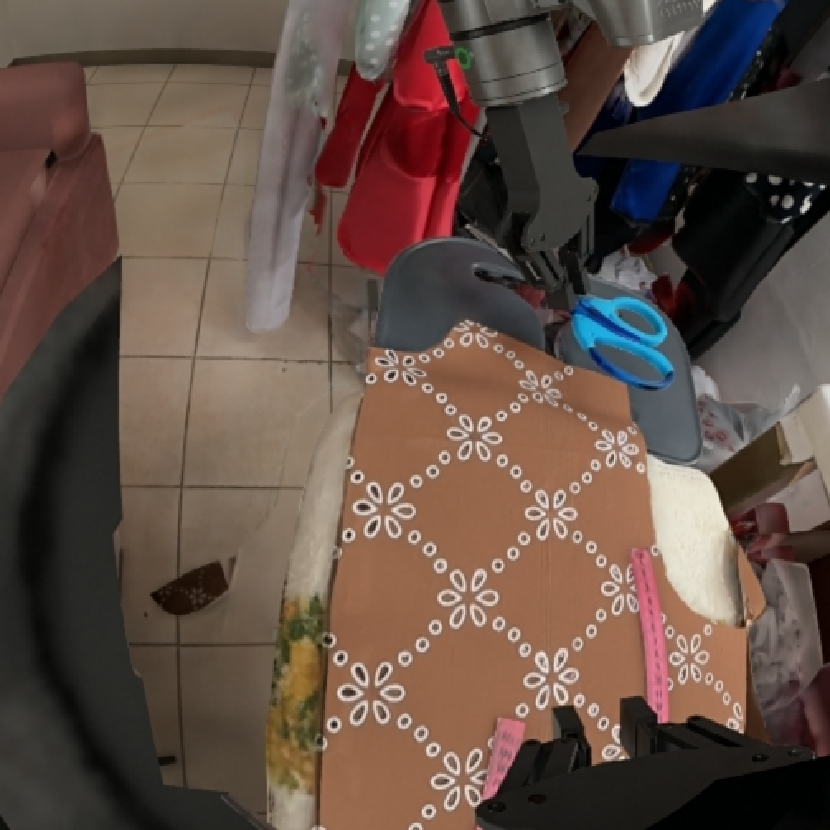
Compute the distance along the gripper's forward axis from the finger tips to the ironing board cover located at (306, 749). ~9.3 centimeters
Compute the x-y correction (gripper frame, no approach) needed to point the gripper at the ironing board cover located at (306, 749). 13.1 centimeters to the left; 5.7 centimeters down
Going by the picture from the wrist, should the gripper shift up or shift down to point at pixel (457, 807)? down
